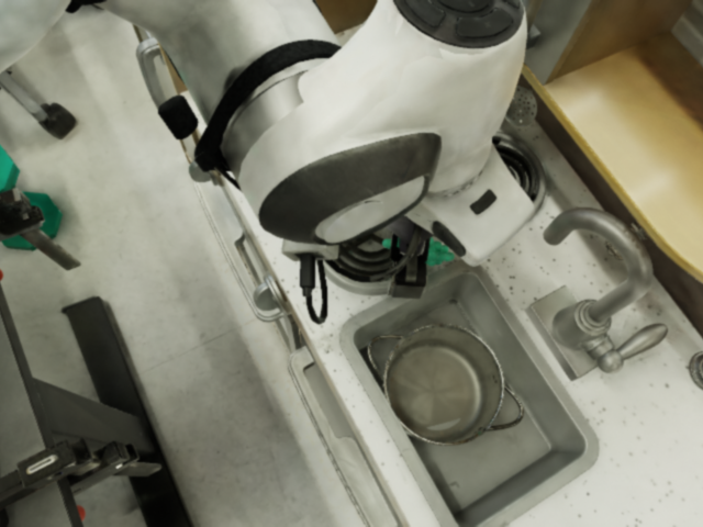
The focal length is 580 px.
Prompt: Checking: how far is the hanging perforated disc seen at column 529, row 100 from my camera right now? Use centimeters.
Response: 63 cm.

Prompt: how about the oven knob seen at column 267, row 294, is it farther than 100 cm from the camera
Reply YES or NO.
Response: NO.

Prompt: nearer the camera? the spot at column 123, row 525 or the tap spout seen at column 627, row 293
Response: The tap spout seen at column 627, row 293.

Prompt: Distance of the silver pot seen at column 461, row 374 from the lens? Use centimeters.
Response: 67 cm.

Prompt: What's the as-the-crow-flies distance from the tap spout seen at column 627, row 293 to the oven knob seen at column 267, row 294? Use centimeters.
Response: 38 cm.

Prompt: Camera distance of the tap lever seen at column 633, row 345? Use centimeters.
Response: 57 cm.

